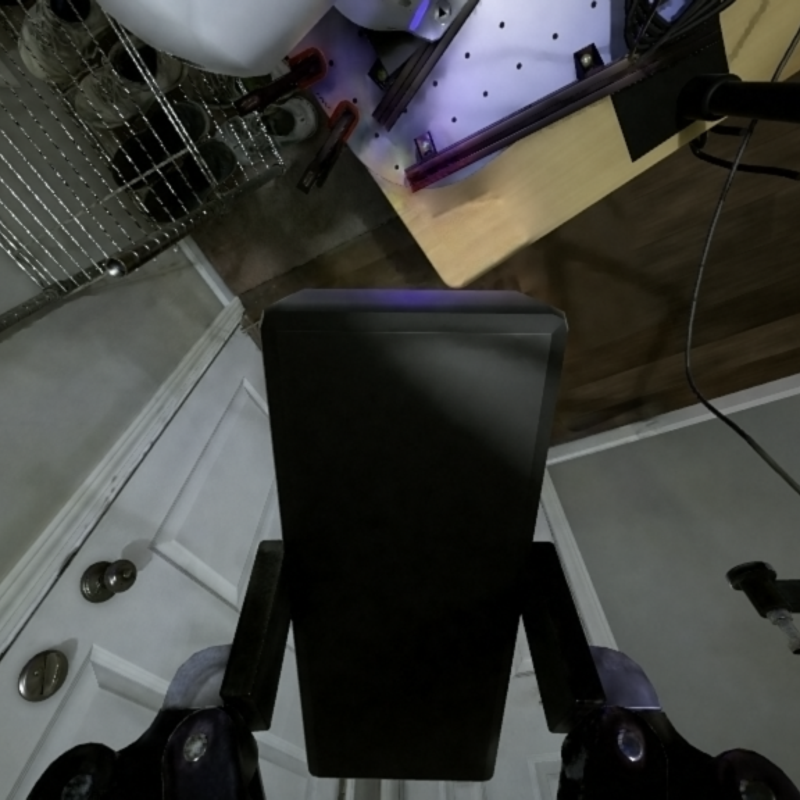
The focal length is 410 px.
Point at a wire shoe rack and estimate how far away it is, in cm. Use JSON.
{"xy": [128, 261], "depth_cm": 42.6}
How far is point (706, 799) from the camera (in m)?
0.07
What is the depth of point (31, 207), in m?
0.81
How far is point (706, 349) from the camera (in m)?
1.48
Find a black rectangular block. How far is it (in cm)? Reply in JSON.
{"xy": [388, 636], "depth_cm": 11.1}
